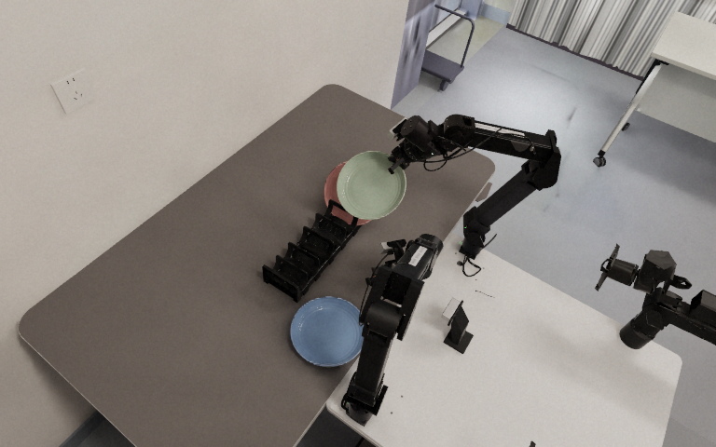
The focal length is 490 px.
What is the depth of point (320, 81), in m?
1.931
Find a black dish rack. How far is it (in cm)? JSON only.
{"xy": [306, 262], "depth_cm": 141.1}
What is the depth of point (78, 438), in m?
1.717
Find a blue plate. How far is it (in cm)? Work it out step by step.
Location: (316, 331)
Edges: (326, 296), (326, 366)
Span in pixels = 366 - 296 = 70 px
Physical span ≈ 19.2 cm
Distance from the camera = focal length * physical span / span in pixels = 490 * 19.2 / 70 = 134.4 cm
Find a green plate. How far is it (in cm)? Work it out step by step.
Location: (377, 185)
Edges: (347, 162), (394, 209)
Span in pixels = sqrt((394 - 347)^2 + (209 - 162)^2) = 66 px
Physical span ≈ 19.5 cm
Distance from the camera = focal length * physical span / span in pixels = 490 * 19.5 / 66 = 144.8 cm
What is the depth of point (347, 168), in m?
1.388
